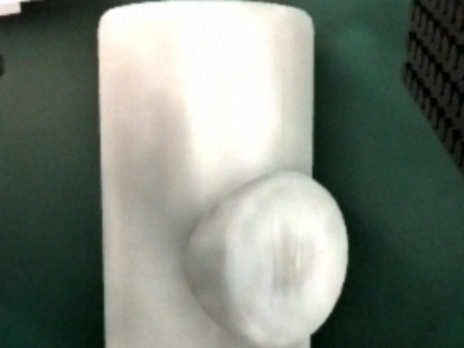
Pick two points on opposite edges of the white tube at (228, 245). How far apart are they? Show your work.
Physical size ~ 5.0 cm
Edges: (102, 249), (347, 243)
Size in pixels = sqrt((347 - 102)**2 + (249 - 243)**2) = 245 px
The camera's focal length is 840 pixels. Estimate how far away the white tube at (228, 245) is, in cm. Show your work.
Distance = focal length * physical size / size in pixels = 840 * 5.0 / 245 = 17.1 cm
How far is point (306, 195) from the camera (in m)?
0.16
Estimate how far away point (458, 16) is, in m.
0.10
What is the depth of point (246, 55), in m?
0.16
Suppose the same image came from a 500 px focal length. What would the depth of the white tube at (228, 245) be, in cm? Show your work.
Distance = focal length * physical size / size in pixels = 500 * 5.0 / 245 = 10.2 cm
